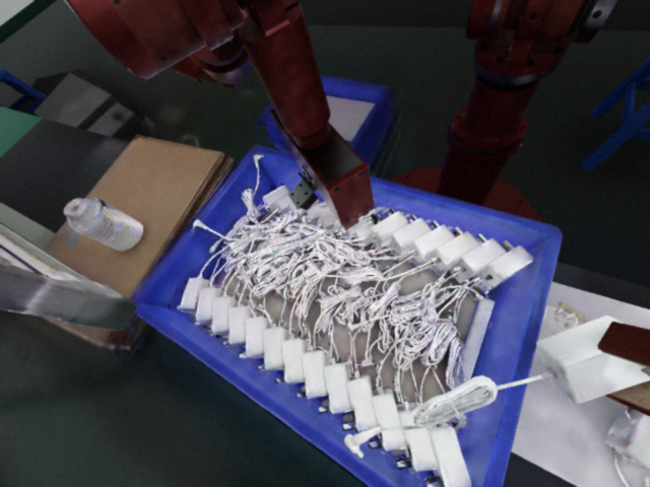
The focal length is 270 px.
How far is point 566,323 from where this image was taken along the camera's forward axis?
345 mm

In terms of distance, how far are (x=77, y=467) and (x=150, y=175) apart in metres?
0.53

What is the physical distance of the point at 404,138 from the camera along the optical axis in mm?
1517

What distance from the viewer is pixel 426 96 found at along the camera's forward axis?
162.0 cm

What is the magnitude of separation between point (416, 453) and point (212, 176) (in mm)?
569

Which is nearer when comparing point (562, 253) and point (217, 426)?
point (217, 426)

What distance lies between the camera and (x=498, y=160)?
1.818 feet

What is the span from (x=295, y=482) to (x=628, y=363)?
379mm

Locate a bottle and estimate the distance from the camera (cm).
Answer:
(108, 219), 45.7 cm

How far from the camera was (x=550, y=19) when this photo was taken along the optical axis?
33.8 cm

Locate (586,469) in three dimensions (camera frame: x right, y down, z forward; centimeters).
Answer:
(29.5, 25.5, 30.4)

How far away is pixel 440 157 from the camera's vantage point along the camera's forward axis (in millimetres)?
1411

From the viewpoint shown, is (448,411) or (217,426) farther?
(217,426)

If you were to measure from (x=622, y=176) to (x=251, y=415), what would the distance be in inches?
66.56

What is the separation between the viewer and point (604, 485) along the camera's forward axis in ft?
0.97

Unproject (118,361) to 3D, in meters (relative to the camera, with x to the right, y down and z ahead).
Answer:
(-0.370, 0.212, 0.482)

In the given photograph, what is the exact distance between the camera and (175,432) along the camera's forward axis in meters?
0.41

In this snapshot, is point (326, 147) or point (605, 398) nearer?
point (326, 147)

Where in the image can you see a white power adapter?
(594, 377)
